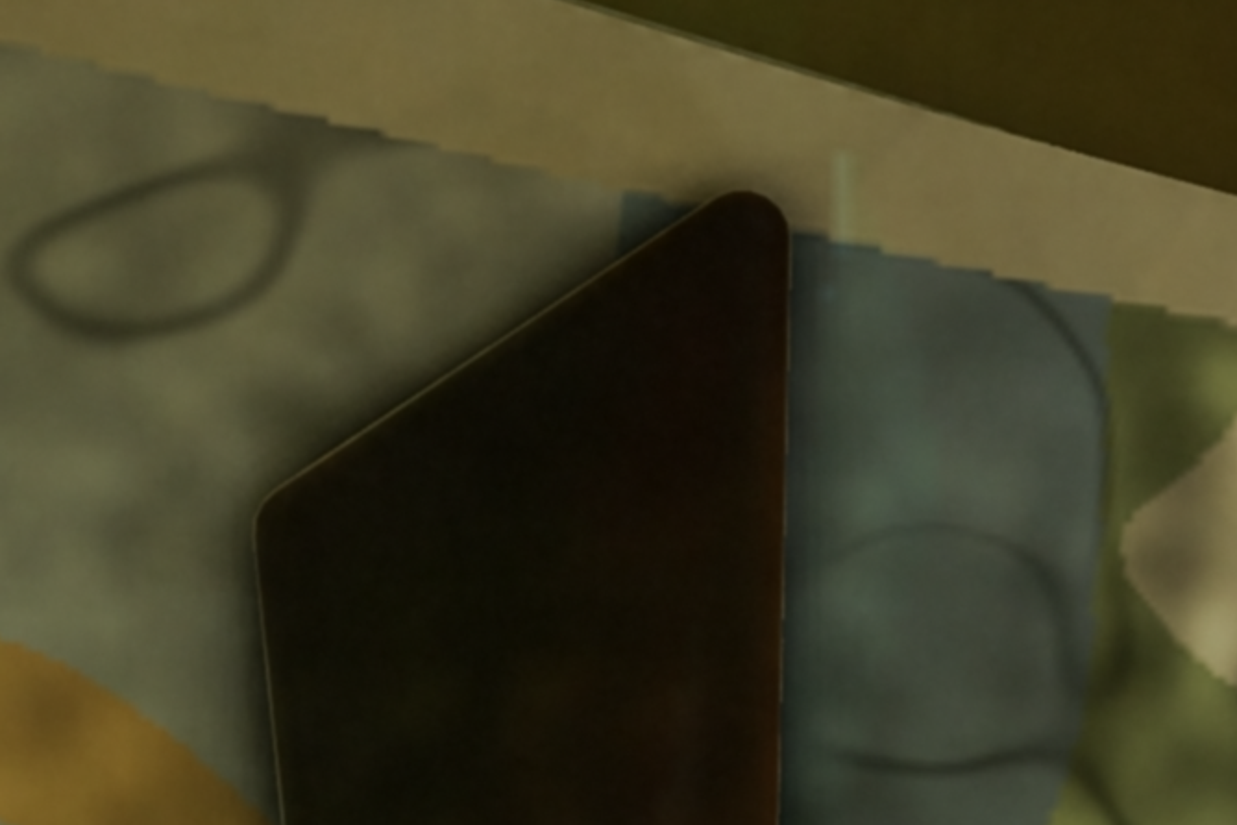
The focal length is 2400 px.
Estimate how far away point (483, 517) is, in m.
0.23
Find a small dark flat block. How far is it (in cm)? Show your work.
Position in the image: (544, 787)
Edges: (264, 649), (781, 660)
Span in pixels = √((781 - 264)² + (660 - 649)²) = 517 px
True span ≈ 5.1 cm
Depth = focal length · true span / span in pixels = 2400 · 5.1 / 517 = 23.7 cm
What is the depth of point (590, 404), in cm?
23.4
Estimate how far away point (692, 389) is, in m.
0.23
